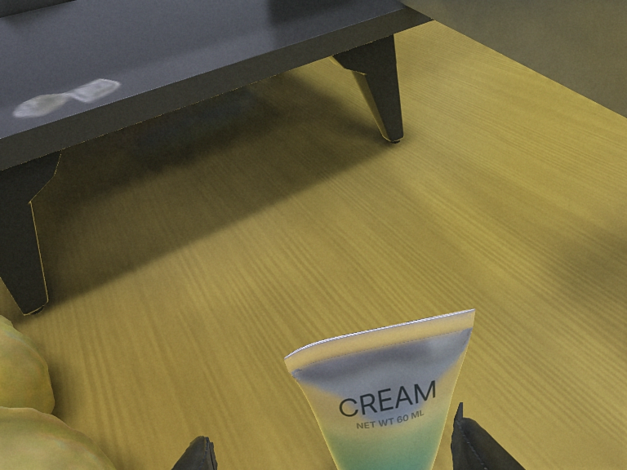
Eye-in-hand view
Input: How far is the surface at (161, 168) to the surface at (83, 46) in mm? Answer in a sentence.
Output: It's about 136 millimetres.
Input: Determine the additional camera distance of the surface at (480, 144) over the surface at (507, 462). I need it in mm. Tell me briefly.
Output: Estimated 315 millimetres.
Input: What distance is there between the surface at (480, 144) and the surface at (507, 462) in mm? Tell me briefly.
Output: About 364 millimetres, straight-line.
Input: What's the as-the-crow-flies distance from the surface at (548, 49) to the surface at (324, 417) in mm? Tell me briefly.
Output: Close to 191 millimetres.
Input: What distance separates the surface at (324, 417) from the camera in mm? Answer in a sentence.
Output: The depth is 122 millimetres.
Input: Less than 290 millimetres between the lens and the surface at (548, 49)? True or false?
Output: true
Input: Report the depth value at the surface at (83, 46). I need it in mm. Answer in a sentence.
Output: Its depth is about 306 millimetres.
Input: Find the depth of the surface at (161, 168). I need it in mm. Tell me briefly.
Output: Somewhere near 417 millimetres.
